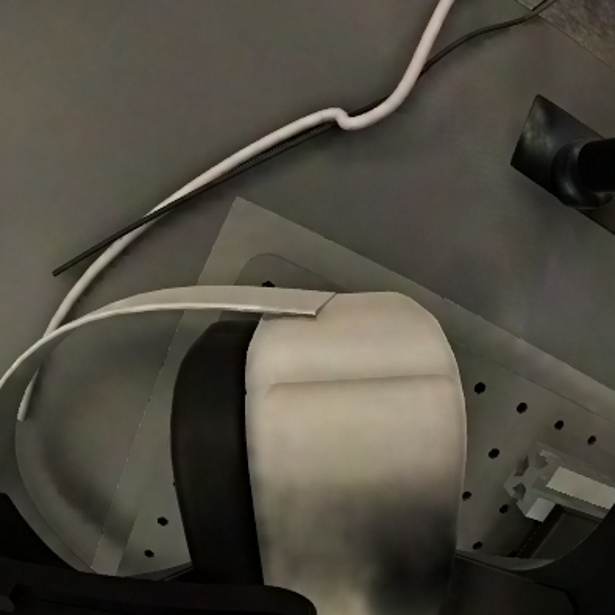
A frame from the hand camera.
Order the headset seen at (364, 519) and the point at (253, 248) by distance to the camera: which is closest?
The headset seen at (364, 519).
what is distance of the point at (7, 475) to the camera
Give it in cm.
18.9 cm.
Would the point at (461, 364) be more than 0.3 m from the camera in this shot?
No.
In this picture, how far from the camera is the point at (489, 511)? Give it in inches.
8.2 in.
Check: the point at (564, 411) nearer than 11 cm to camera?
No.
